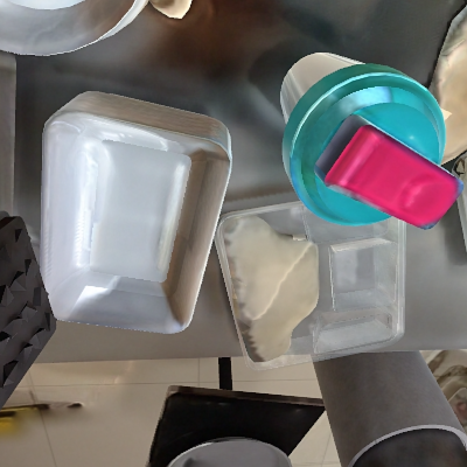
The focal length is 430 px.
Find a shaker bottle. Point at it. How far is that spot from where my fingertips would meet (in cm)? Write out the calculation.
Where the fingertips would meet: at (282, 263), depth ≈ 7.2 cm
Shaker bottle: at (374, 158), depth ≈ 21.6 cm
Ahead = object depth − fingertip depth = 21.6 − 7.2 = 14.4 cm
Right of the fingertips ≈ 5.0 cm
Down from the fingertips ≈ -4.3 cm
Distance = √(ahead² + right² + down²) = √(14.4² + 5.0² + (-4.3)²) = 15.8 cm
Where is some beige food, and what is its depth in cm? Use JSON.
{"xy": [288, 281], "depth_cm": 42.4}
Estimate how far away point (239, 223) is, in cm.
38.1
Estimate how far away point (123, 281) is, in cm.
35.1
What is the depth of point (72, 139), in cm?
27.4
